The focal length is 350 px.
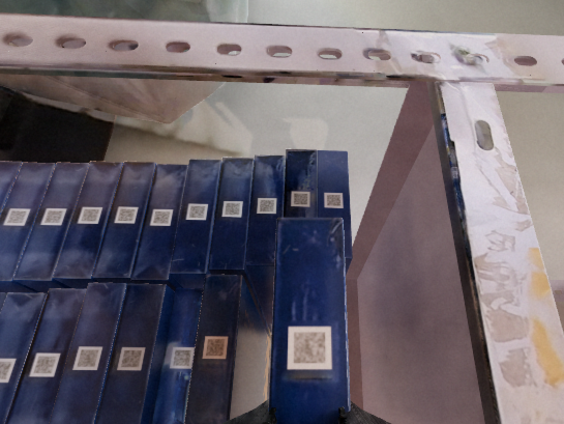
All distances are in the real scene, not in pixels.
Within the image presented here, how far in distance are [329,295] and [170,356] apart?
167 millimetres

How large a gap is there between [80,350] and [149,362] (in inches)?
1.76

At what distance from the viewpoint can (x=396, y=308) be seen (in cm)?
30.7

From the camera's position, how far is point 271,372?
0.114 m

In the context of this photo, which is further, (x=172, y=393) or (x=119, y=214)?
(x=119, y=214)

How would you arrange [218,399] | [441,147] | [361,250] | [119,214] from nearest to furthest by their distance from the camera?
[441,147]
[218,399]
[119,214]
[361,250]

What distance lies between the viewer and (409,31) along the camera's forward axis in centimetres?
18.9

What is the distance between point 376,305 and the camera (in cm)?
39.2

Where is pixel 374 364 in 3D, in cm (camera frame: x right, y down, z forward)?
(10.9, 17.9, 39.0)

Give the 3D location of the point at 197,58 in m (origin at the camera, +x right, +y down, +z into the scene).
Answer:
(-0.040, -0.073, 0.182)

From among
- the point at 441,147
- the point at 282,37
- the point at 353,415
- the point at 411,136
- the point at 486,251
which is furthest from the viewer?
the point at 411,136

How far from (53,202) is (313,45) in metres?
0.229

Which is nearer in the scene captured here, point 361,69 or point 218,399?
point 361,69

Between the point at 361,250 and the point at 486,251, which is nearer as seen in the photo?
the point at 486,251

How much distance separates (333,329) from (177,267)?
165mm

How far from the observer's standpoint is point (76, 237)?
10.66 inches

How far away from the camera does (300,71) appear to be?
0.176 meters

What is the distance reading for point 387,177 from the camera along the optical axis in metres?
0.296

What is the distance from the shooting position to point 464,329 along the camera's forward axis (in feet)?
0.581

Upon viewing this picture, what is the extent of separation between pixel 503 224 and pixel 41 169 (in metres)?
0.328

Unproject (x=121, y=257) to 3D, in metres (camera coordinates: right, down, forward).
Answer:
(-0.114, 0.034, 0.262)

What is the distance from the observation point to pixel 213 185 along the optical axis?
28.9 cm

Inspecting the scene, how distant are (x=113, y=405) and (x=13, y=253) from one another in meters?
0.135
